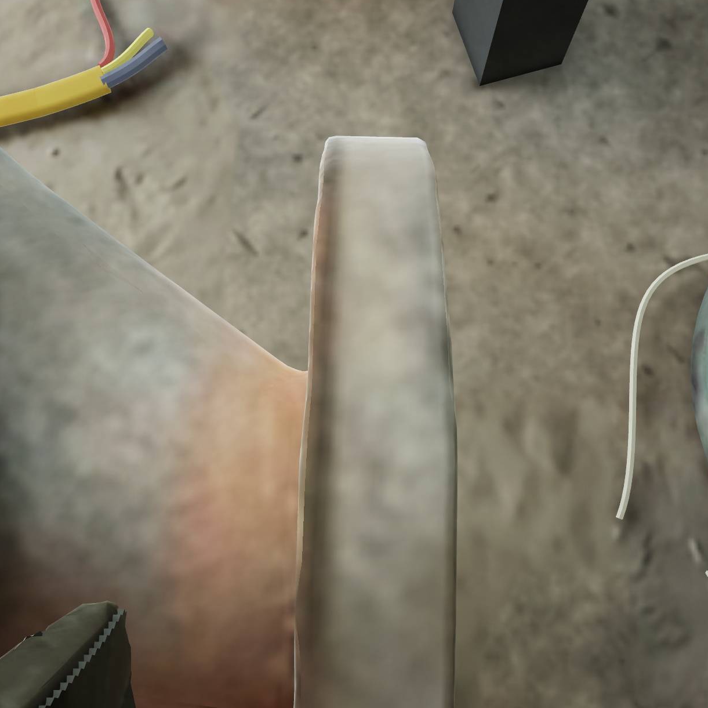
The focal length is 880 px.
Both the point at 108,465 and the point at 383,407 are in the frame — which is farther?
the point at 108,465

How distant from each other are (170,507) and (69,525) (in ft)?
0.06

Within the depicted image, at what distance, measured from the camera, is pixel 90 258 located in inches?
7.29

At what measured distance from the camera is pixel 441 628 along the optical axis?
105 mm

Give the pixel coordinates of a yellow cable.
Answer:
(71, 93)

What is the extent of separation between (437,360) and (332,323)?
0.59 inches

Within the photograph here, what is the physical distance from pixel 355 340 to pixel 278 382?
0.219ft

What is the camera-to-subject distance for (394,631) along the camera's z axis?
4.13 inches

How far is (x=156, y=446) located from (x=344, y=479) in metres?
0.06

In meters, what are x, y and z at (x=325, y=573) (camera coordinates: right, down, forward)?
(-0.003, 0.026, 0.106)

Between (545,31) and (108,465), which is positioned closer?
(108,465)

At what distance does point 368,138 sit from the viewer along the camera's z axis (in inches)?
6.46

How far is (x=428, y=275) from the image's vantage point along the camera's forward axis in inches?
4.90

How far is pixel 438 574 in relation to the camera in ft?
0.35

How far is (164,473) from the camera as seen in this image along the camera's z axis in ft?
0.53

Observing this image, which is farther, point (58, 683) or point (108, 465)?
point (108, 465)

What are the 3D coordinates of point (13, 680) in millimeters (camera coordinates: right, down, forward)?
(-23, 22, 60)

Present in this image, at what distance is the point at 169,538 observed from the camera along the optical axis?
157mm
